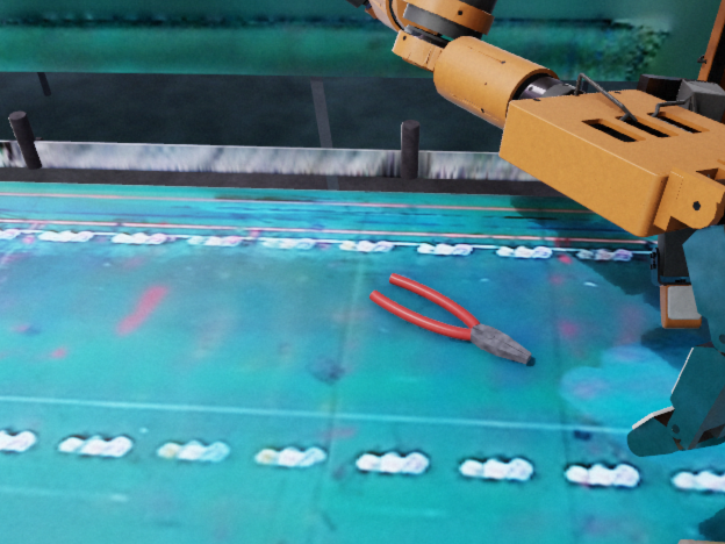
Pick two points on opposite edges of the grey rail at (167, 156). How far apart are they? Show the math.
True size ~ 42.3 cm
Edge pixels: (38, 153), (400, 163)
Apparent size = sqrt((400 - 38)**2 + (163 - 153)**2) = 362 px
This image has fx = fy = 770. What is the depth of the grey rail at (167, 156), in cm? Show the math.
Depth = focal length * true size / apparent size = 770 * 42.3 / 362 = 90.0 cm
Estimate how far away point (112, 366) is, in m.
0.65
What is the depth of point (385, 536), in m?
0.53
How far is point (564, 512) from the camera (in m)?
0.54
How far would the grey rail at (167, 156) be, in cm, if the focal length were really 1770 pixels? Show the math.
Depth = focal length * true size / apparent size = 1770 * 42.3 / 362 = 206.8 cm
